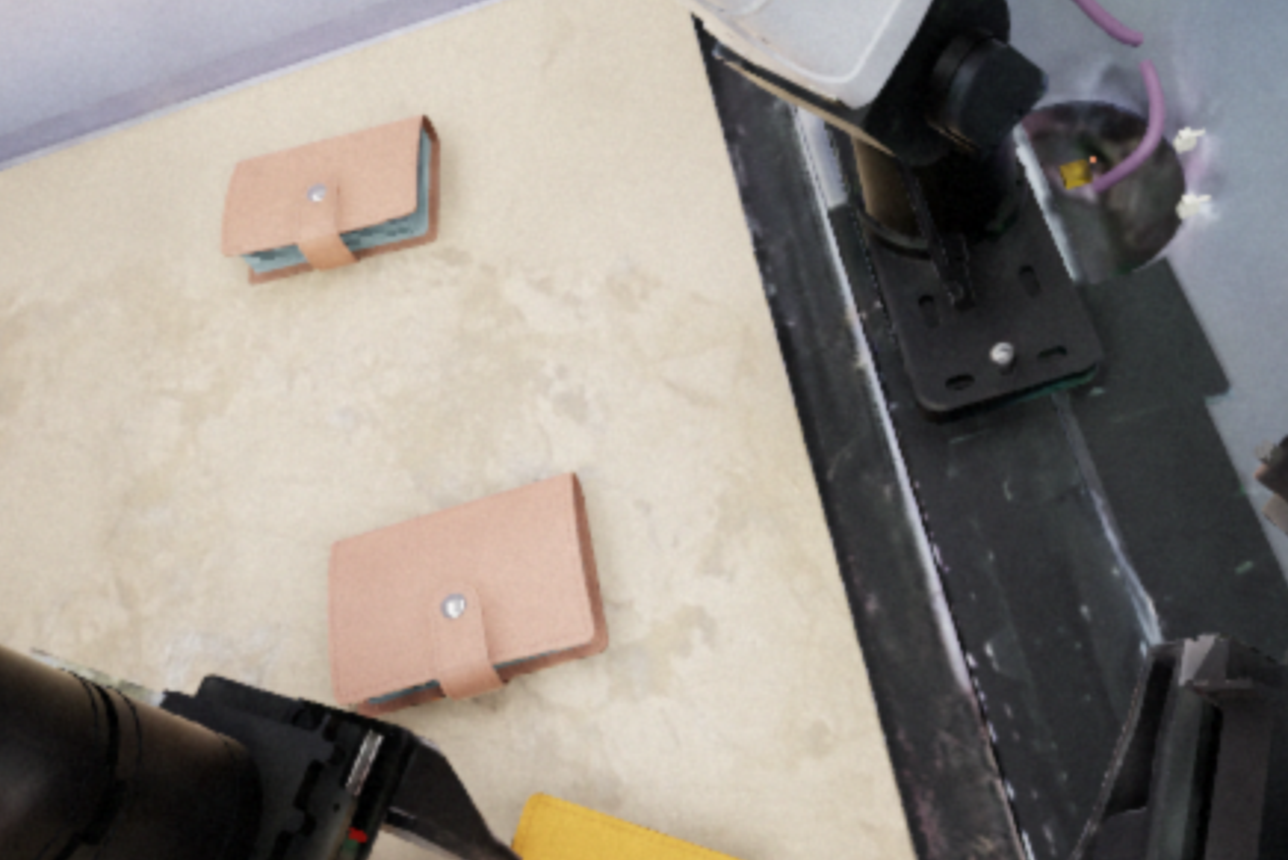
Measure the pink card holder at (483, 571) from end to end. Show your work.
Physical span ≈ 11.1 cm
Endpoints: (328, 641), (596, 560)
Span in pixels = √((596 − 328)² + (641 − 560)²) = 280 px
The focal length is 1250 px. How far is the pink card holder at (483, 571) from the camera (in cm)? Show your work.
Distance from the camera = focal length × physical span ÷ span in pixels = 1250 × 11.1 ÷ 280 = 49.6 cm
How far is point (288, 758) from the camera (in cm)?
35.9
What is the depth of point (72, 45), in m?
0.751
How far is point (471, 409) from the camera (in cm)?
56.5
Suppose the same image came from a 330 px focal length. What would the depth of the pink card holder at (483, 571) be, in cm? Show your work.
Distance from the camera = focal length × physical span ÷ span in pixels = 330 × 11.1 ÷ 280 = 13.1 cm
